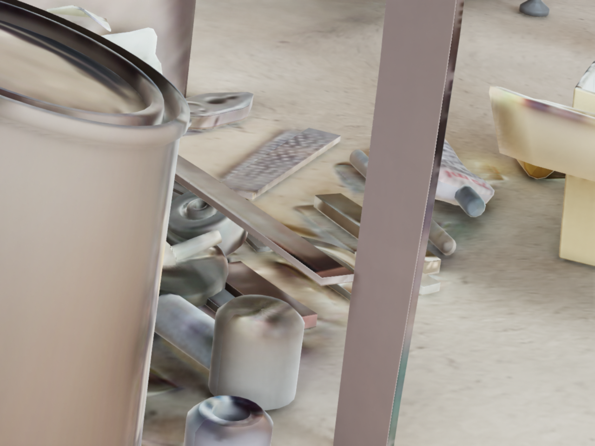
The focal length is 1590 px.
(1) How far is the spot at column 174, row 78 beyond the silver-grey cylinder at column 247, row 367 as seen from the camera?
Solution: 44.7 cm
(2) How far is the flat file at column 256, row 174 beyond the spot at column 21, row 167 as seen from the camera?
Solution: 50.3 cm
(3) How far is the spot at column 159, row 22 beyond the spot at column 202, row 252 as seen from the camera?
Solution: 27.0 cm
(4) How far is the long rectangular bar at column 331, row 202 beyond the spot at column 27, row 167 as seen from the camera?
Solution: 45.8 cm
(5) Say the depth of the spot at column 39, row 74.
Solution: 64.3 cm
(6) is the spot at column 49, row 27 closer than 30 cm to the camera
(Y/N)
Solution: N
